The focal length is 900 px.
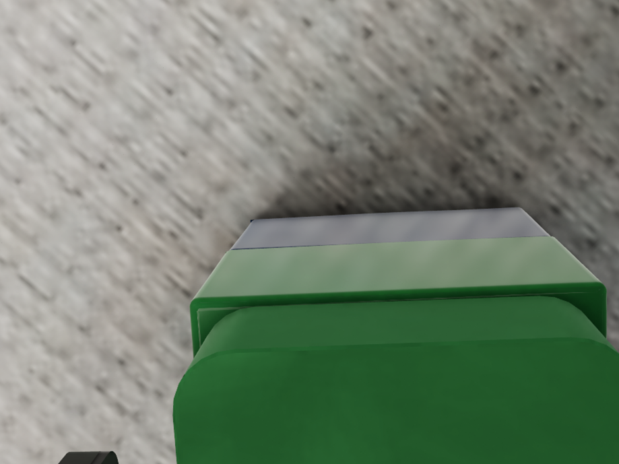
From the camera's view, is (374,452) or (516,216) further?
(516,216)

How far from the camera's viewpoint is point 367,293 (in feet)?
0.441

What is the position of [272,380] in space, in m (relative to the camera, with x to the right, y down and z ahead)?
(-0.005, 0.019, 0.115)

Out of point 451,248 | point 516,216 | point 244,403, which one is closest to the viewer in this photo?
point 244,403

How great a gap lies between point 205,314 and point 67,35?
97 millimetres

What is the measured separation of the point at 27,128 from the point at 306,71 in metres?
0.066

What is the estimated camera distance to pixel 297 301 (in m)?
0.135

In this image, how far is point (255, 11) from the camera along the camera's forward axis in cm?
20.0

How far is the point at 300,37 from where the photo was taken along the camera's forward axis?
200 millimetres

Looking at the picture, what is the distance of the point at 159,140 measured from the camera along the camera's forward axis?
207 mm

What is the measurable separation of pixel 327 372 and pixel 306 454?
1.2 cm

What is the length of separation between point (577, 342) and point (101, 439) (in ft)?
0.473

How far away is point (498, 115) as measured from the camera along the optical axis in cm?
20.0

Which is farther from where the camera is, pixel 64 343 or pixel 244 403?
pixel 64 343

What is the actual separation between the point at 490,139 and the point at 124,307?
0.310 ft

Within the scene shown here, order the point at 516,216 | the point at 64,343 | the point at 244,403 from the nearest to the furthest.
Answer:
the point at 244,403 < the point at 516,216 < the point at 64,343

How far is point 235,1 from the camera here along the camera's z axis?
0.655 ft

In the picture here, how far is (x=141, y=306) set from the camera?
21.5cm

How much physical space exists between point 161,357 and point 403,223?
0.069 meters

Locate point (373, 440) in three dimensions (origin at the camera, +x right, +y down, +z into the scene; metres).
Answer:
(0.008, 0.027, 0.115)

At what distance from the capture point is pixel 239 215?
209 mm

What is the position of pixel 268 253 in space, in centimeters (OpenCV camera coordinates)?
(-0.8, 0.4, 16.7)

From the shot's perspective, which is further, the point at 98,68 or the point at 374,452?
the point at 98,68
